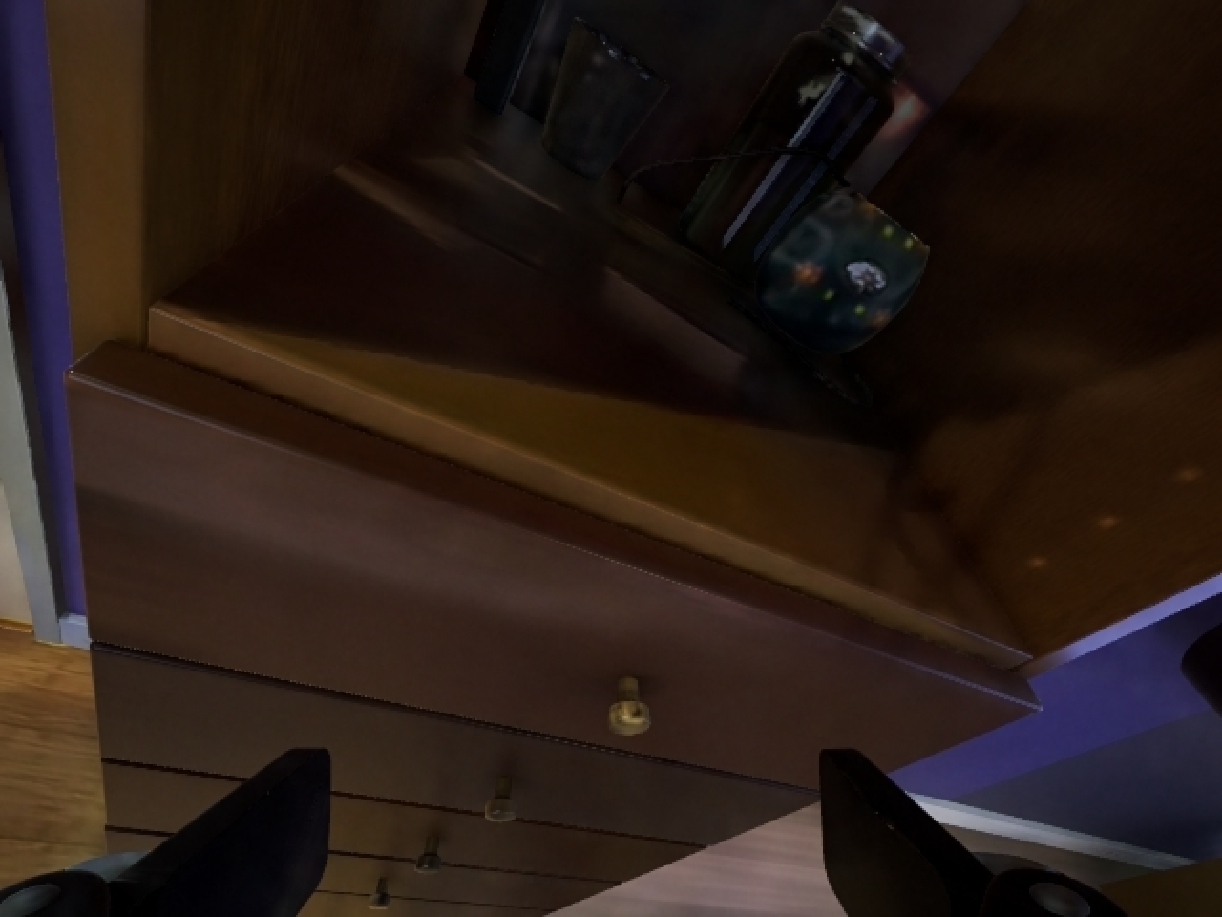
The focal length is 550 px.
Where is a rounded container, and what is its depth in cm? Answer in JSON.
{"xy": [837, 281], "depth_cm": 34.5}
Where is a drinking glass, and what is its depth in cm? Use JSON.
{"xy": [585, 96], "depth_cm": 35.1}
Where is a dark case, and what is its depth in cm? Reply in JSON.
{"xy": [495, 94], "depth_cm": 37.9}
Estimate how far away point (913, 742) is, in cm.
25.7
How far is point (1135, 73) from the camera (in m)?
0.301
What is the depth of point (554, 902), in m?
0.479
